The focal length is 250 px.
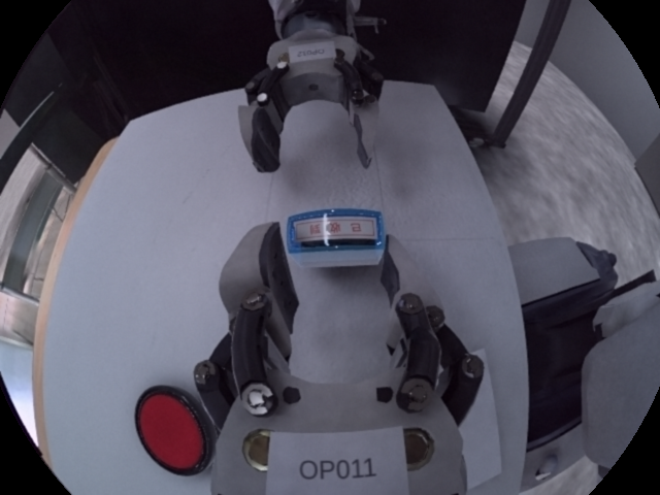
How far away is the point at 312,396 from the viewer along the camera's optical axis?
60 millimetres

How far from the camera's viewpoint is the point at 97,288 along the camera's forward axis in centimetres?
16.6

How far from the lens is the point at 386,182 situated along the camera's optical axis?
0.650 ft

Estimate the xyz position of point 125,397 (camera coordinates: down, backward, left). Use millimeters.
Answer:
(123, -125, 167)

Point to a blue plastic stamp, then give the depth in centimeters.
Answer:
(309, 248), 10.7 centimeters

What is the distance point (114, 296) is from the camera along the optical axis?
0.533 feet

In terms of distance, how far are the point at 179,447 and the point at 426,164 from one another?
0.299m

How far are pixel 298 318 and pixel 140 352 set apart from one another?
0.135 metres

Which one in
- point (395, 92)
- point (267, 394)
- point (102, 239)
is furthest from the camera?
point (395, 92)

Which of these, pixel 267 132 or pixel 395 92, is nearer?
pixel 267 132

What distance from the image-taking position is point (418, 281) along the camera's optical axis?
96 millimetres

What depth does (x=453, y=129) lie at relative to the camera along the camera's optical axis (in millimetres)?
230

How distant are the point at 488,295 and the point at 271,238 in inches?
6.15

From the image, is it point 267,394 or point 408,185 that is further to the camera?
point 408,185

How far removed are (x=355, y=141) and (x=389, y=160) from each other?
3.9 centimetres

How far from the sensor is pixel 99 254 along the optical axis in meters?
0.182

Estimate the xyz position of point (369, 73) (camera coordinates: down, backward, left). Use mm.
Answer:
(-133, -154, -30)

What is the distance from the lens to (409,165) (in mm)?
206
